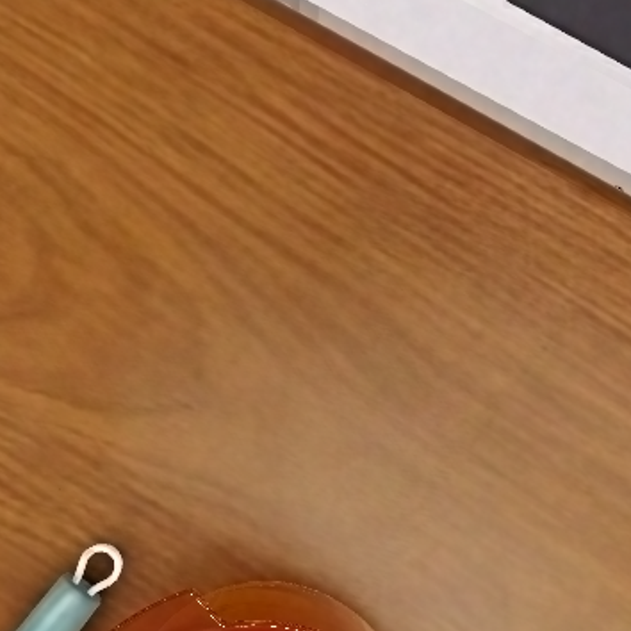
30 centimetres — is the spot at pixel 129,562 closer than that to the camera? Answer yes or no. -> yes
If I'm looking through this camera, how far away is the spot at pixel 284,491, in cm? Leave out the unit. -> 14.8
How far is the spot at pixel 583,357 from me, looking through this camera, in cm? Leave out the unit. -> 15.8
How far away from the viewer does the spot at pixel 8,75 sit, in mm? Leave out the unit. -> 168
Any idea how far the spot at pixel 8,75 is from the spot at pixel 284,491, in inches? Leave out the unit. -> 6.0
